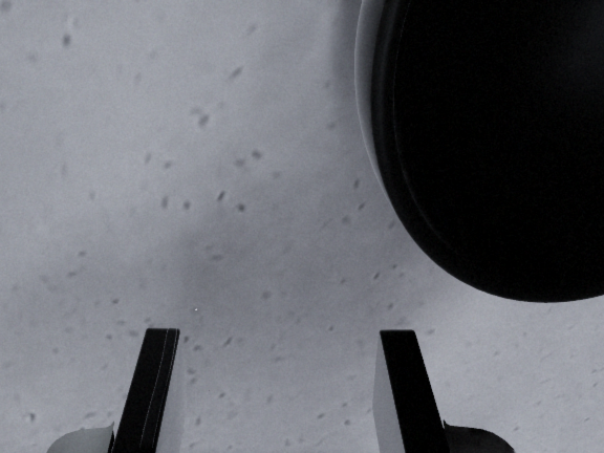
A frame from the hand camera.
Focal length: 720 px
[request] Depth to pixel (162, 370), please. Answer in centimetres. No need to be exact.
[reply] 13
[request] Tell me how far into the scene pixel (253, 384) sits, measured from the camera. Answer in centimetres. No need to be exact.
[reply] 24
[request] How far does the camera sit from pixel (210, 141)? Answer in centimetres. No need to be exact.
[reply] 20
[request] Is the camera closer to pixel (599, 139) than to pixel (386, 412)?
[reply] nope
